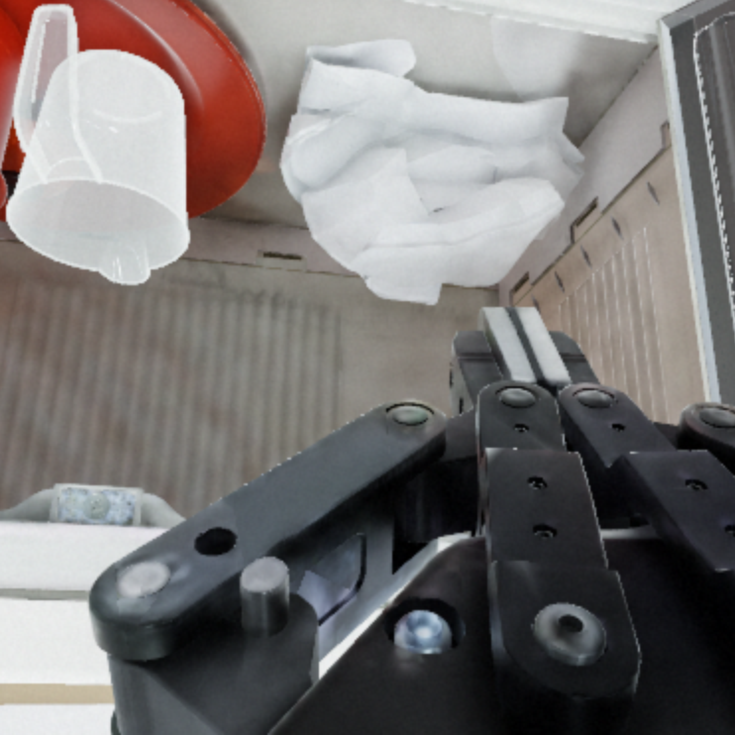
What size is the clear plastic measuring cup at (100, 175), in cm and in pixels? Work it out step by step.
Physical size: about 10.9 cm
Opposite edges: (94, 271), (110, 49)
Size in the image = sqrt((110 - 94)^2 + (271 - 49)^2) = 223 px
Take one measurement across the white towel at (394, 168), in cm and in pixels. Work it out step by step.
Physical size: about 13.6 cm
Opposite edges: (287, 131), (552, 225)
Size in the image = sqrt((552 - 287)^2 + (225 - 131)^2) = 281 px
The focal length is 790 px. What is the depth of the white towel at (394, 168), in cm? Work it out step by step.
Depth = focal length * physical size / size in the image = 790 * 13.6 / 281 = 38.2 cm
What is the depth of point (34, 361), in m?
0.501
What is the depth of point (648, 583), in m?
0.089
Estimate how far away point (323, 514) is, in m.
0.098
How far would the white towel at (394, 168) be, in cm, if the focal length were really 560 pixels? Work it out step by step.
Depth = focal length * physical size / size in the image = 560 * 13.6 / 281 = 27.1 cm
